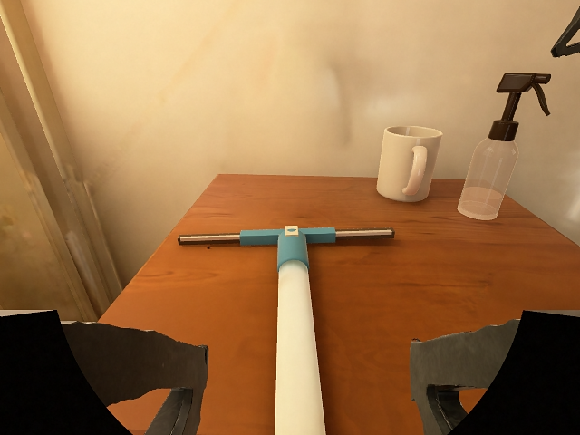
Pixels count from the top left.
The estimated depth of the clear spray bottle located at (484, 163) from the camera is 38 centimetres.
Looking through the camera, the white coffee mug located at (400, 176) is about 44 centimetres away.
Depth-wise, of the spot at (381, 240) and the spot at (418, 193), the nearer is the spot at (381, 240).
